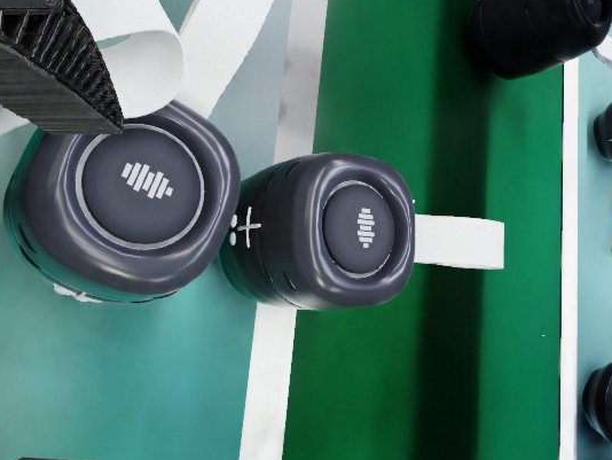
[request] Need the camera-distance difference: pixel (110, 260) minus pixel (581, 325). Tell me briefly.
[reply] Around -490 mm, I think.
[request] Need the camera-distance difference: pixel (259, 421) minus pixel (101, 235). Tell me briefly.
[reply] Around 190 mm, I think.
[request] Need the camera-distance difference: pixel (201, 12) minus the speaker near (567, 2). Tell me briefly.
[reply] Around -252 mm, I think.
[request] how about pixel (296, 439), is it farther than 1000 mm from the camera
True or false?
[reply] false
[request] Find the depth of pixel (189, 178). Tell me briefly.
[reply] 272 mm from the camera.
